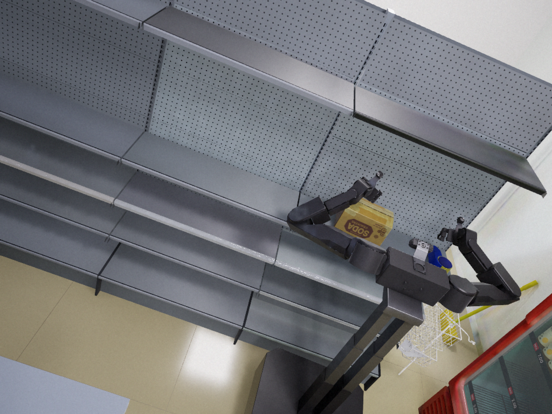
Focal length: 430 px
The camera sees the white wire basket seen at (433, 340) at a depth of 2.61 m.
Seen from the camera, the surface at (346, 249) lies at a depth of 1.77 m.
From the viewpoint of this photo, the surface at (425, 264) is 1.75 m away.
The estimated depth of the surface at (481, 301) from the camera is 1.81 m.
